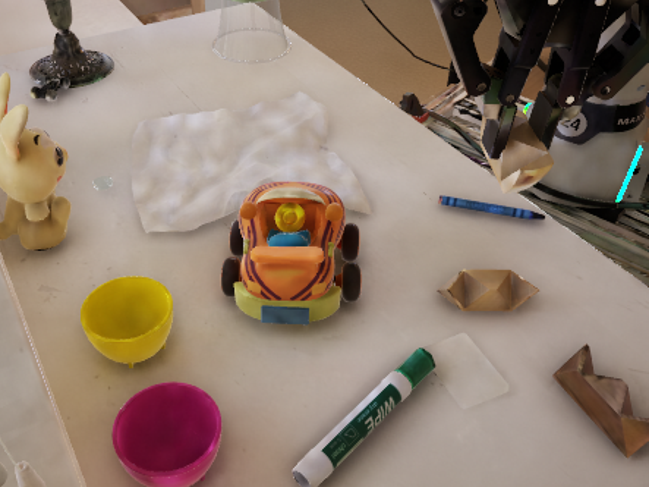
[request] For my lab report, what is the width of the magenta bowl (millimetres)?
[reply] 58 mm
[request] The yellow cup width (millimetres)?
[reply] 58 mm
[request] What is the distance between the camera and the magenta bowl (millimetres)?
[reply] 388 mm
[request] Can you tell whether the orange toy car @ x=282, y=273 is broader than 60 mm? True or false?
[reply] true
